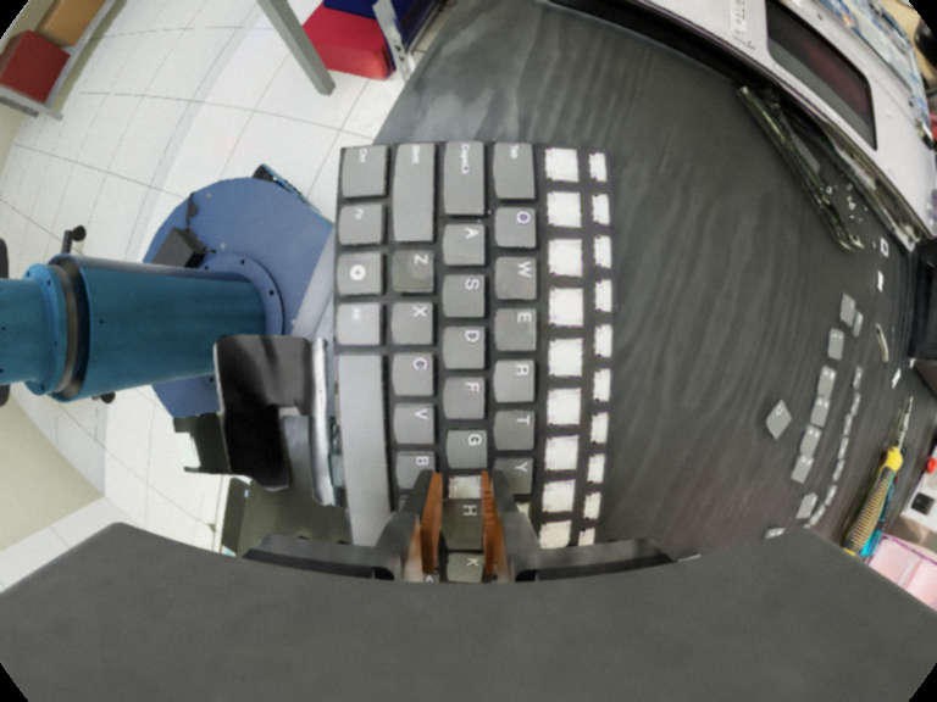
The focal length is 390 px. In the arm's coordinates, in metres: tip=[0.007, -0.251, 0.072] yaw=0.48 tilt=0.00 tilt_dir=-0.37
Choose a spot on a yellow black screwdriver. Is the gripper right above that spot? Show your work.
Yellow black screwdriver: at (866, 505)
Spot straight below the gripper: (462, 469)
Offset right in the image ≈ 0.265 m
Offset up in the image ≈ -0.054 m
Image right, in the arm's axes = (cos(yaw), sin(yaw)) = (cos(0.48), sin(0.48)) = (0.887, 0.462)
Image up, in the arm's axes = (-sin(yaw), cos(yaw)) = (-0.462, 0.887)
Move = offset right * image right + offset up * image up = 0.265 * (0.887, 0.462) + (-0.054) * (-0.462, 0.887) = (0.260, 0.075) m
Target = tip + move = (0.007, -0.251) + (0.260, 0.075) = (0.267, -0.176) m
Distance to move = sqrt(0.260^2 + 0.075^2) = 0.271 m
Lined up (within 0.02 m)? 0.271 >= 0.02, so no
